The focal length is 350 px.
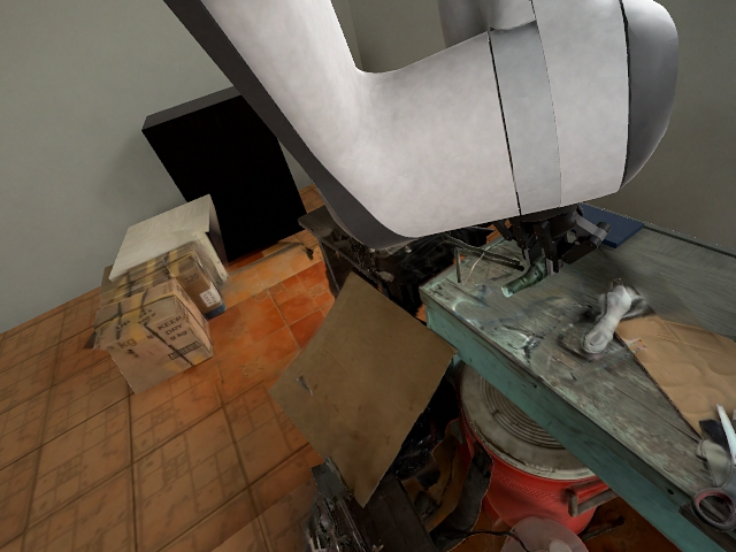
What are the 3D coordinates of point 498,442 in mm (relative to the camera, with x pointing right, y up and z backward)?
(263, -335, -711)

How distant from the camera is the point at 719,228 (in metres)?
1.348

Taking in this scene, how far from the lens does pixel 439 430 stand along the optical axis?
910 mm

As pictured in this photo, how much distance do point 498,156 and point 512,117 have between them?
0.016m

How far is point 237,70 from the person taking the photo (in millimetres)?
119

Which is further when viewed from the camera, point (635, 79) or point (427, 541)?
point (427, 541)

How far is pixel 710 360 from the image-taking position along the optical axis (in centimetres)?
52.3

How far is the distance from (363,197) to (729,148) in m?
1.654

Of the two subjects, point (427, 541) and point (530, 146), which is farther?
point (427, 541)

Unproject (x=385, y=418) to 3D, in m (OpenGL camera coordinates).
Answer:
(0.043, -0.344, -0.854)

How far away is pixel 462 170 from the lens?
16.7 centimetres

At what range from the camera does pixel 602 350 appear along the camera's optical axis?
56.1 cm

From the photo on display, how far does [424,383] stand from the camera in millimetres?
828

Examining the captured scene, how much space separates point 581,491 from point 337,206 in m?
0.773

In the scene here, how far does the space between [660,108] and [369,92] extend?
0.126m

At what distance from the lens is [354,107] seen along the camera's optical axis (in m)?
0.161
